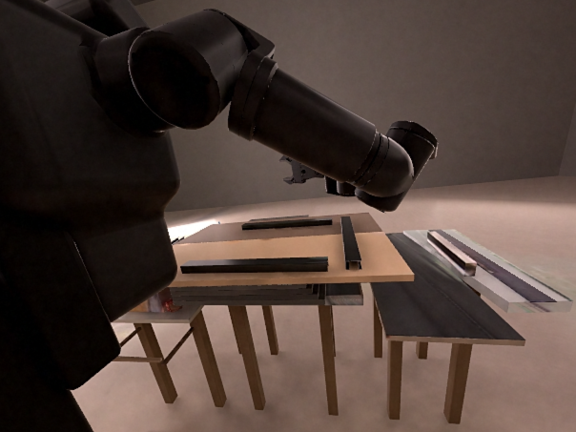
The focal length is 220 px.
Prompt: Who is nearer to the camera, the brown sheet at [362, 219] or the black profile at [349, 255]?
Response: the black profile

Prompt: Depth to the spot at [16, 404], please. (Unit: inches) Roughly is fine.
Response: 8 inches

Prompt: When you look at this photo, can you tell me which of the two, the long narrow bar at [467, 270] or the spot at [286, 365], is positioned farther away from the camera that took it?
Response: the spot at [286, 365]

